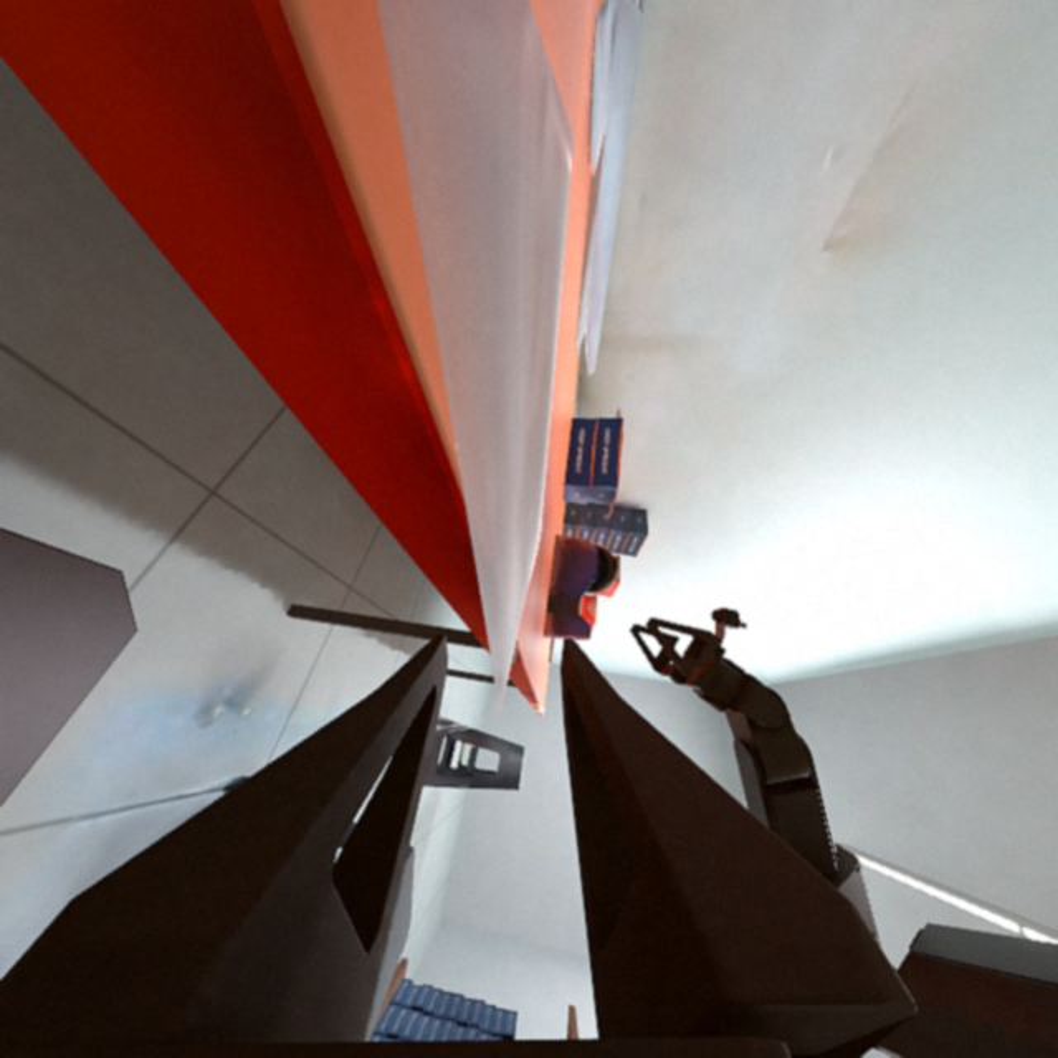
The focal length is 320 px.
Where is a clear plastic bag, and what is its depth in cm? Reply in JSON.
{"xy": [468, 100], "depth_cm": 3.1}
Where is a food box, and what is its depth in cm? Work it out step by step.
Location: (609, 435)
Endpoints: (602, 503), (612, 418)
Size in pixels = √((612 − 602)² + (503 − 418)²) = 86 px
Physical size ≈ 19.7 cm
Distance = focal length × physical size / size in pixels = 320 × 19.7 / 86 = 73.3 cm
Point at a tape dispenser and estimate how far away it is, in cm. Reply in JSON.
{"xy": [564, 607], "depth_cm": 47.8}
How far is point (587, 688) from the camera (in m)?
0.07
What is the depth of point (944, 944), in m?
0.30
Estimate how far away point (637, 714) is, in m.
0.07
